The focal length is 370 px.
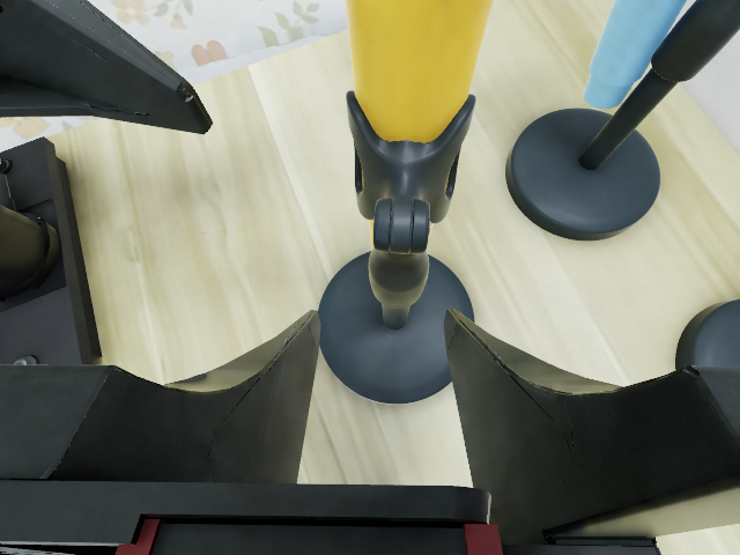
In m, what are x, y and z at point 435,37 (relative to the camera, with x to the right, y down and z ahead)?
(0.014, -0.052, 0.080)

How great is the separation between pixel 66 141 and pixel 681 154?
1.771ft

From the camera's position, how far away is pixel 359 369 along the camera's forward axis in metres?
0.251

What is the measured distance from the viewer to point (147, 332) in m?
0.285

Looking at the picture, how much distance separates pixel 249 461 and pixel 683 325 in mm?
313

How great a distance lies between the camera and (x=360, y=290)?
26.6cm

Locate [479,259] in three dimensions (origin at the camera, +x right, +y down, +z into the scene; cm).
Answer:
(8.5, -1.4, 28.8)

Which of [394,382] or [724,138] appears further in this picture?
[724,138]

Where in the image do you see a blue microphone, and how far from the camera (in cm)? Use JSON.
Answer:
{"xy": [613, 75], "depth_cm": 21.5}

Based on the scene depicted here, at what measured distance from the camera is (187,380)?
0.255 ft

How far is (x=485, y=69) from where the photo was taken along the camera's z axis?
13.42 inches

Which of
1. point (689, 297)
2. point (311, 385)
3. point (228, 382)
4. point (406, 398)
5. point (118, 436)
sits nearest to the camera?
point (118, 436)

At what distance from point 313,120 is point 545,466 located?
0.330 m

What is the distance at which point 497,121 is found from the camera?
1.062 ft

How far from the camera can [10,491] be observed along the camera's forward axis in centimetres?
3.2

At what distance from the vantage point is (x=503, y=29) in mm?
354

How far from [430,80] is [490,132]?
0.260m

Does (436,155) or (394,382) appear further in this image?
(394,382)
